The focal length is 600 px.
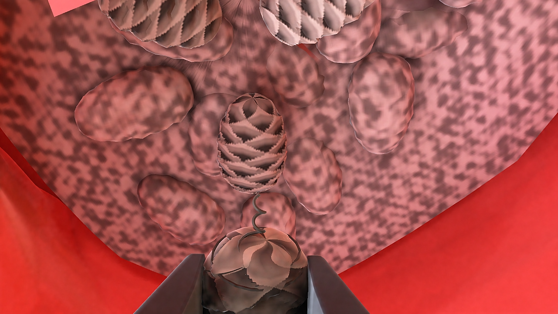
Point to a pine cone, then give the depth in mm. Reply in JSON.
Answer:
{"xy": [247, 134], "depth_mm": 187}

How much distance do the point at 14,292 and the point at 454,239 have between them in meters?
0.183

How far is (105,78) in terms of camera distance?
0.202 m

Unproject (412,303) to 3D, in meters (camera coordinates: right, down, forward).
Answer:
(0.055, 0.061, 0.249)

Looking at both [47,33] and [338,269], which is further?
[338,269]

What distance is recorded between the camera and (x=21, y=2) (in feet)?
0.606

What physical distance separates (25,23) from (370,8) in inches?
4.26

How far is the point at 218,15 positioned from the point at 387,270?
0.169m

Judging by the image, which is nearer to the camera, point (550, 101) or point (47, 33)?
point (47, 33)

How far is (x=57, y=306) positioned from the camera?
0.204 metres

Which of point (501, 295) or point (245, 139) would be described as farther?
point (501, 295)

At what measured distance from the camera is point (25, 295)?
186 millimetres

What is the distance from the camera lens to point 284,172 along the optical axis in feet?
0.759

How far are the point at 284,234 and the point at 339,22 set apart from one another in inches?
3.02

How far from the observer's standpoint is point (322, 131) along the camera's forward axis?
22.3 cm

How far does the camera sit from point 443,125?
22.7 centimetres

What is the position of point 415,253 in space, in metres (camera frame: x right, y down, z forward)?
(0.065, 0.046, 0.284)

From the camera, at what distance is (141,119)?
7.64 inches
